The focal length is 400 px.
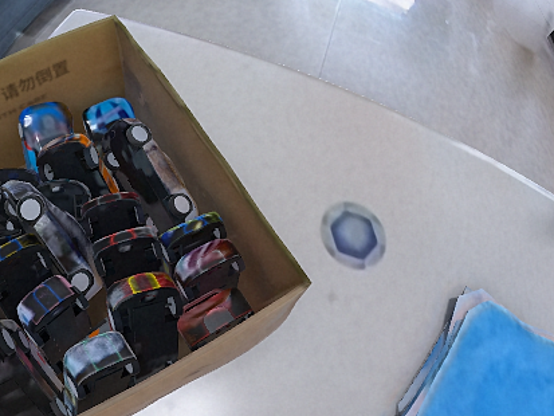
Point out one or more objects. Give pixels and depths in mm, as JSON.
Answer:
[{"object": "blue cloth", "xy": [492, 384], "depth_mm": 209}]

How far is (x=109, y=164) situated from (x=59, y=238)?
5.4 centimetres

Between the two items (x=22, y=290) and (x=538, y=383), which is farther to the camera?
(x=538, y=383)

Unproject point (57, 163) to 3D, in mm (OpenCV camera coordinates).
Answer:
(-105, -23, 170)

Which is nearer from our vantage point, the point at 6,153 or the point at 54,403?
the point at 54,403

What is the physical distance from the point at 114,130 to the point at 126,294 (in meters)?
0.086

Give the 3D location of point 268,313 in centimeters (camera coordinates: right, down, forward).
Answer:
(-0.3, 3.7, 13.5)

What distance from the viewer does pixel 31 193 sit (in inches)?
5.53

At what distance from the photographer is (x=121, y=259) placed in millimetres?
159

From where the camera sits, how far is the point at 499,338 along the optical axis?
22.4 centimetres

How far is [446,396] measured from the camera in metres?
0.205

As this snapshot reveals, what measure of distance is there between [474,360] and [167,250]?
197mm

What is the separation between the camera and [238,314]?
145 mm

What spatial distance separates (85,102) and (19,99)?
0.043m

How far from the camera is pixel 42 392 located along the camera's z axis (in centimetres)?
13.3

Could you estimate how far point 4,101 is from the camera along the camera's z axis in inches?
6.62

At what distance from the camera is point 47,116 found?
0.186m
